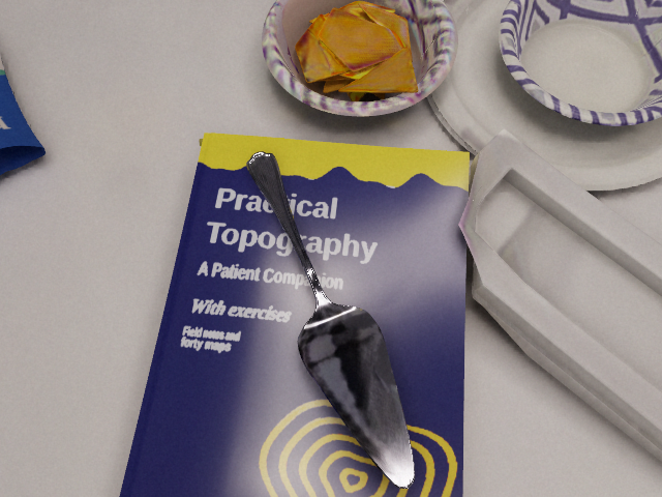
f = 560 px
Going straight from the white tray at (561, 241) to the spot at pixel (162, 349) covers 26 centimetres.
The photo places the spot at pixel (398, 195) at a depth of 37 centimetres.
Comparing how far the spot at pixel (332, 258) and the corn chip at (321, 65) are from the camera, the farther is the corn chip at (321, 65).
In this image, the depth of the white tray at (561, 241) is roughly 37 centimetres.
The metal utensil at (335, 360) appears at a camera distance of 32 centimetres.
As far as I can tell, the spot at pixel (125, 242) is 41 centimetres from the camera.
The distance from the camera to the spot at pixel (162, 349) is 33 centimetres.
